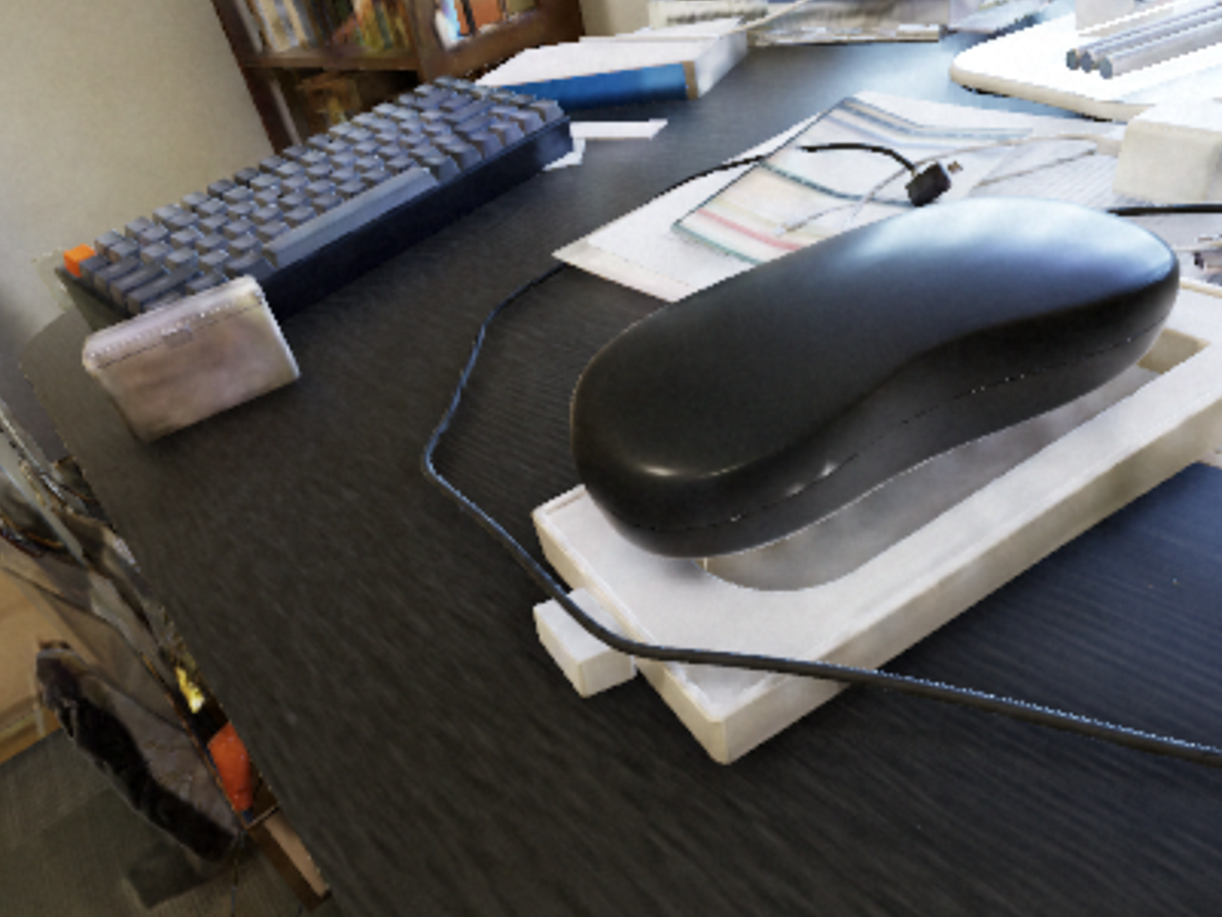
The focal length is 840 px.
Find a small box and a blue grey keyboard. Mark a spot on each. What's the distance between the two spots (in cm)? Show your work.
Small box: pixel (196, 348), depth ≈ 37.0 cm
Blue grey keyboard: pixel (287, 248), depth ≈ 45.2 cm
Difference in the image plane ≈ 7.0 cm
Depth difference = 45.2 - 37.0 = 8.2 cm
Straight-line distance = √(difference in the image plane² + depth difference²) = √(7.0² + 8.2²) = 10.8 cm
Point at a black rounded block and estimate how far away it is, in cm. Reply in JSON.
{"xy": [790, 443], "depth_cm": 19.1}
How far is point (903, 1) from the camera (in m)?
0.557
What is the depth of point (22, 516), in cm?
115.2
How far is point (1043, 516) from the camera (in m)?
0.200
